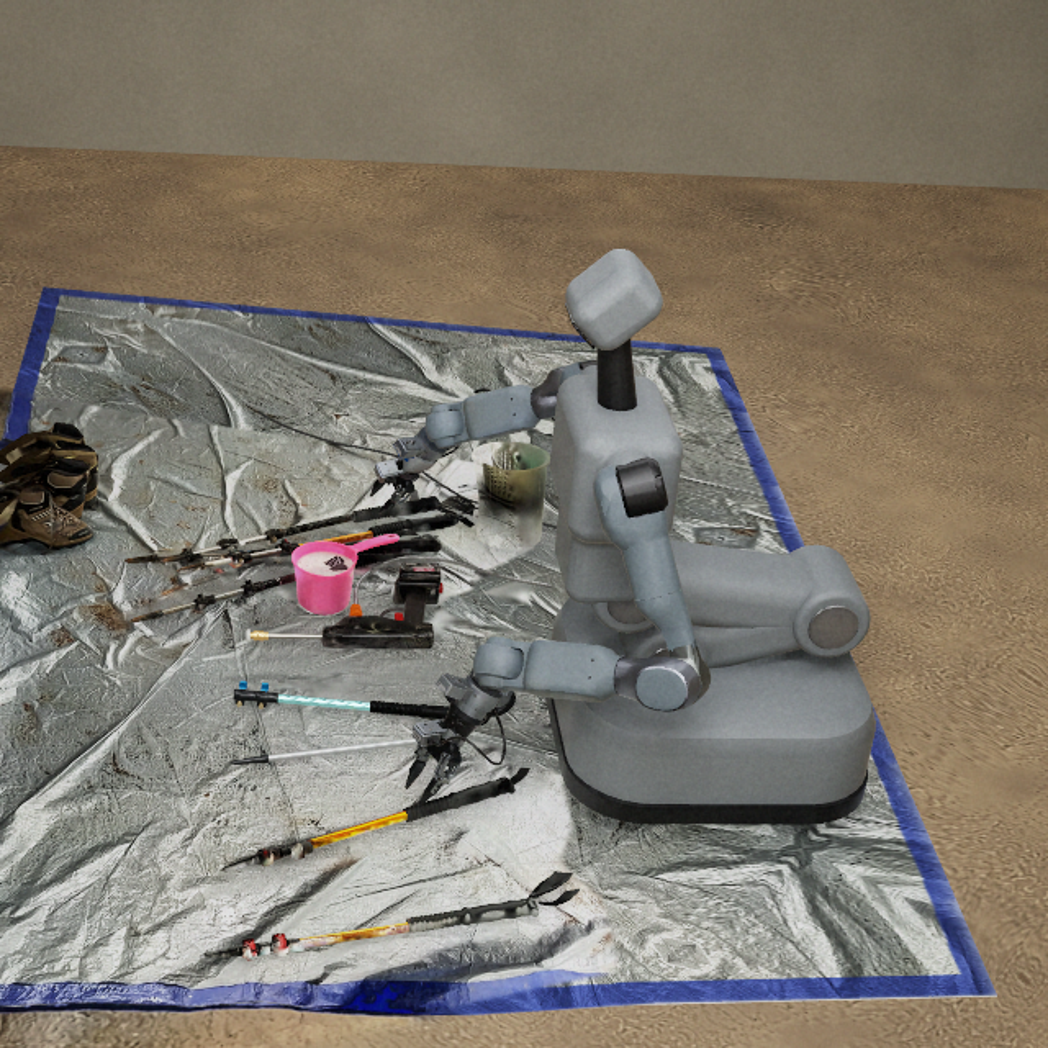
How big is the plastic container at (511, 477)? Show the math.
Physical size ≈ 26.0 cm
Opposite edges: (510, 442), (510, 549)
Size in pixels = 549 - 442 = 107 px
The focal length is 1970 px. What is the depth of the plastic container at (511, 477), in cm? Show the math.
Distance from the camera = focal length × physical size / size in pixels = 1970 × 26.0 / 107 = 478.7 cm
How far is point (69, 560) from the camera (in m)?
4.482
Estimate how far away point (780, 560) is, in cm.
386.8
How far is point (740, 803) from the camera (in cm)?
375.4
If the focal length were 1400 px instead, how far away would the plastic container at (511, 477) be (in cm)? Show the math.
Distance from the camera = focal length × physical size / size in pixels = 1400 × 26.0 / 107 = 340.2 cm
